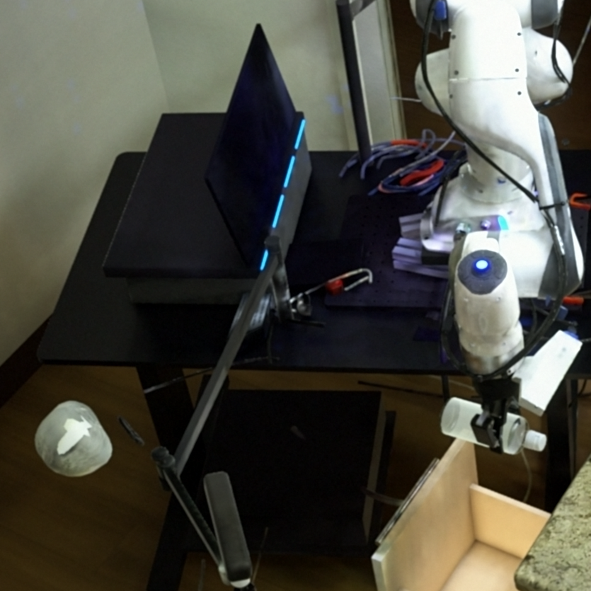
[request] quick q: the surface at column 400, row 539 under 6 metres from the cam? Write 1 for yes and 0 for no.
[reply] 1
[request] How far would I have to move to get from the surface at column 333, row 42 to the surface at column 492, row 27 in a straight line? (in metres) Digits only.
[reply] 1.39
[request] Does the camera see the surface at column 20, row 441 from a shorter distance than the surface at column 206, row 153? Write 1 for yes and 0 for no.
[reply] 0
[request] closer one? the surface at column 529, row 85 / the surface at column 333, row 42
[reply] surface at column 529, row 85
